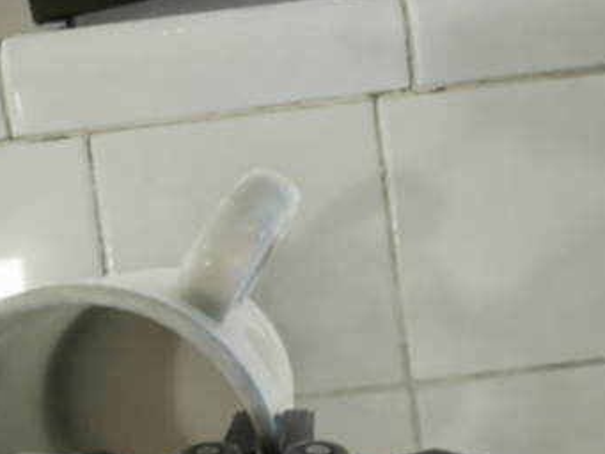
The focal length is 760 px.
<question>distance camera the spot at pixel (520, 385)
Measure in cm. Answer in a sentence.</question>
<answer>Looking through the camera, the spot at pixel (520, 385) is about 29.3 cm away.</answer>
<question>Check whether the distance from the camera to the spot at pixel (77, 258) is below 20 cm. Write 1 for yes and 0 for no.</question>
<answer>0</answer>
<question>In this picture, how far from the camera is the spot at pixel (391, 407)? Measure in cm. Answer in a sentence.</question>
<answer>The depth at the spot at pixel (391, 407) is 29.2 cm.</answer>
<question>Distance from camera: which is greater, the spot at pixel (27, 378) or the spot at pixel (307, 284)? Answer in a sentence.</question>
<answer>Of the pair the spot at pixel (27, 378) and the spot at pixel (307, 284), the one farther out is the spot at pixel (307, 284).</answer>
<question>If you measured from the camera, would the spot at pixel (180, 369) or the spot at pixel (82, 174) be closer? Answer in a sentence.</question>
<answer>Checking the spot at pixel (180, 369) against the spot at pixel (82, 174), the one with less depth is the spot at pixel (180, 369).</answer>
